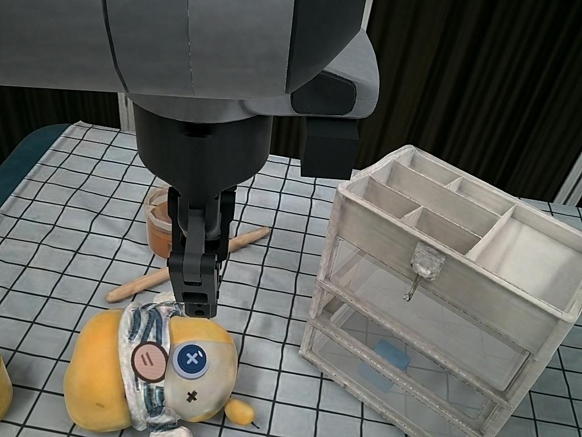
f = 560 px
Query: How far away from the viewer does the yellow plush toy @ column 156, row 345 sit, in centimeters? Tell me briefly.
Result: Around 51.8 cm.
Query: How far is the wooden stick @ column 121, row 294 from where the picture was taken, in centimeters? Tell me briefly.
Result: The wooden stick @ column 121, row 294 sits about 66.8 cm away.
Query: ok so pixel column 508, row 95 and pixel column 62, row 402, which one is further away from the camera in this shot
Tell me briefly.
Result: Pixel column 508, row 95 is deeper.
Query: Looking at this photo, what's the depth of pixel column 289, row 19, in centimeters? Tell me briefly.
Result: Approximately 13.5 cm.
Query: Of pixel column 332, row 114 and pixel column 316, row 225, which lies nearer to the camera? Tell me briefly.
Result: Pixel column 332, row 114, it seems.
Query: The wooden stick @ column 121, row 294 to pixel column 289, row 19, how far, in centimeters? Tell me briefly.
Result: Close to 58.5 cm.
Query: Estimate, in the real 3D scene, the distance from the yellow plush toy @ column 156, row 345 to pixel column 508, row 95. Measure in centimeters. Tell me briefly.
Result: I'd say 97.0 cm.
